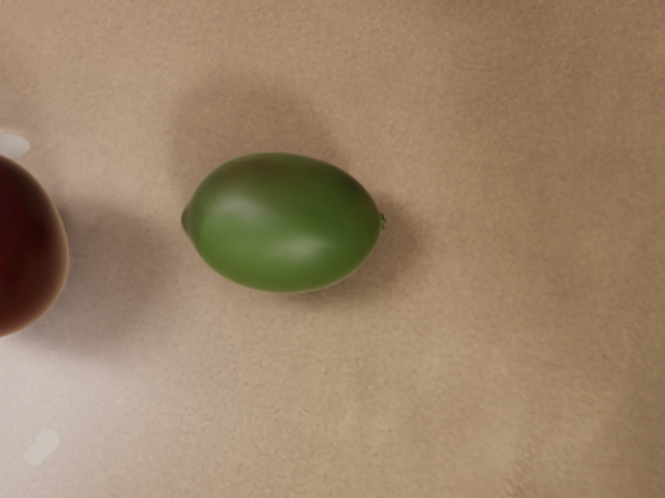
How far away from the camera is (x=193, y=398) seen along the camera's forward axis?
34.2 cm

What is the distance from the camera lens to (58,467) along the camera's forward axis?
0.334 meters

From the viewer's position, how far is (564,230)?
0.362 metres

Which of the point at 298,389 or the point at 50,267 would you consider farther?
the point at 298,389

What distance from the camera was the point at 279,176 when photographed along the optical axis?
12.00 inches

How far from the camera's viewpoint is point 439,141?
36.9cm

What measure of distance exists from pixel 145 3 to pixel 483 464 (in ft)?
0.865

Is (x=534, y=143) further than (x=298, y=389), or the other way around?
(x=534, y=143)

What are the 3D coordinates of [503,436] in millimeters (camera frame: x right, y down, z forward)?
(73, 80, 342)

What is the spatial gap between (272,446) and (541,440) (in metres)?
0.114

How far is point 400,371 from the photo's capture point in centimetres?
34.6

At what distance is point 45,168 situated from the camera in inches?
14.24

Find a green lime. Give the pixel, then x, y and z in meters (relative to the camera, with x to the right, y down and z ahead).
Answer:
(271, 244), at (-0.023, -0.002, 0.300)

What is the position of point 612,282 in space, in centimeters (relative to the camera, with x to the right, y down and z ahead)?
(12.4, 1.5, 35.7)

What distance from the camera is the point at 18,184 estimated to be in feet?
0.933

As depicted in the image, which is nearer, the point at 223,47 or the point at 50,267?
the point at 50,267

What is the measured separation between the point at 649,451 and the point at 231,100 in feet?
0.788

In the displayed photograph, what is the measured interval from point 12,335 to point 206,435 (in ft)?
0.317
